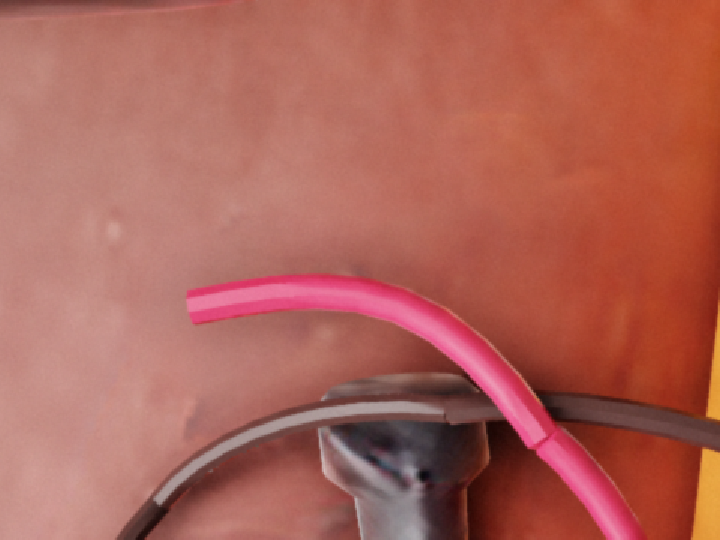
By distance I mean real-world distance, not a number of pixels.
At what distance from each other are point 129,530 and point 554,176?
2.31 inches

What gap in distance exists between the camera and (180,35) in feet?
0.40

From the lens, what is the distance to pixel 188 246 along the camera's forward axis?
0.12 m

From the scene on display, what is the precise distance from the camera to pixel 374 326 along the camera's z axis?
0.12 meters

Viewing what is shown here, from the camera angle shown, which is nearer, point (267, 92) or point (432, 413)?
point (432, 413)

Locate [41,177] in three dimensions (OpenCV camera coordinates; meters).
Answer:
(-0.034, -0.010, 0.121)

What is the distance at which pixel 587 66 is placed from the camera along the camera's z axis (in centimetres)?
12.5

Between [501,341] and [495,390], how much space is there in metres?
0.03

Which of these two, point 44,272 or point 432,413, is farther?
point 44,272

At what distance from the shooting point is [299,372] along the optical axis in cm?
12.1

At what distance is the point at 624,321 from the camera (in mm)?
124

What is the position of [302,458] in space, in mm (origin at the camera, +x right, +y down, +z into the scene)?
(-6, 20, 121)

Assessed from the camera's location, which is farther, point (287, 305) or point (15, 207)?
point (15, 207)

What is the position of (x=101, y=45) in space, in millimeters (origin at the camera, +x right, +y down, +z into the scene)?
(-28, -24, 123)

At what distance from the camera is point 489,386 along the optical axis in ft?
0.31

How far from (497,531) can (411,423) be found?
0.92 inches

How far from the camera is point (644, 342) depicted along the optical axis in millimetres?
124

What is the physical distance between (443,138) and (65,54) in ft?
0.14

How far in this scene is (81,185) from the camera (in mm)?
122

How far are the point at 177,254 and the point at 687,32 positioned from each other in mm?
62
